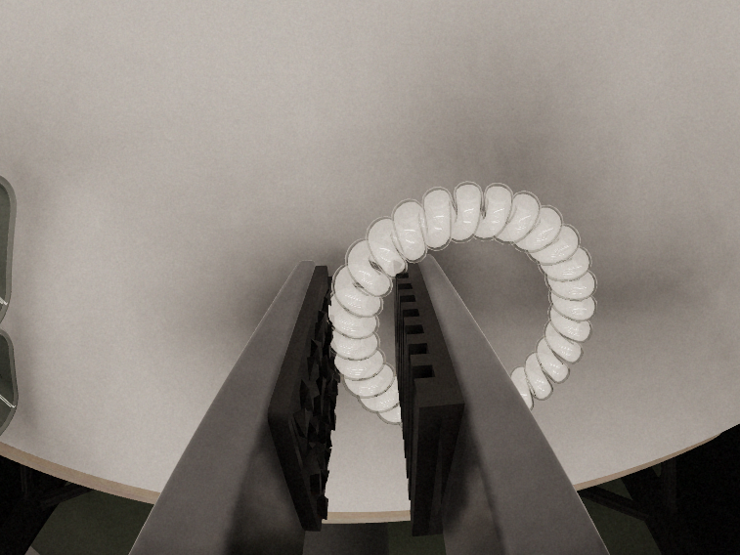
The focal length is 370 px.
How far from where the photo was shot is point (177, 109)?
71 mm

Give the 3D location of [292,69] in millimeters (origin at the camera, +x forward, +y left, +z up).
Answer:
(69, 16, 43)

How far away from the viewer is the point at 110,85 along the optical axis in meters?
0.067

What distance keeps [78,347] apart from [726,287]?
0.737 feet

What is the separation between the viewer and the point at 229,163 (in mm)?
77

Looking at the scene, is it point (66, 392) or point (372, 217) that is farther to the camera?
point (66, 392)

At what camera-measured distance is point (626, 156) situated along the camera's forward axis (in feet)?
0.247

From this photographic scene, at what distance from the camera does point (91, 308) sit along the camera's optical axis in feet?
0.298

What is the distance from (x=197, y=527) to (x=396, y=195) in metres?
0.072

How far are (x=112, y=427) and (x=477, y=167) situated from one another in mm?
150

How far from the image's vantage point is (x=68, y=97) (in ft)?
0.220

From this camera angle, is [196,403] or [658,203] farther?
[196,403]

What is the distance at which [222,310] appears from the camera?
0.298ft

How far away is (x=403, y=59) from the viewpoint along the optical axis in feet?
0.224

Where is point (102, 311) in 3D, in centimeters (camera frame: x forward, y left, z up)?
(9.1, 7.9, -1.1)

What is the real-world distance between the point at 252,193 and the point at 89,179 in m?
0.048

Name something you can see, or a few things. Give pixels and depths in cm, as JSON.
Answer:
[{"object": "white coiled hair tie", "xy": [352, 311], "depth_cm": 5.8}]

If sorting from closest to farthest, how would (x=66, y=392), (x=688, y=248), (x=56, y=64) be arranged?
1. (x=56, y=64)
2. (x=688, y=248)
3. (x=66, y=392)
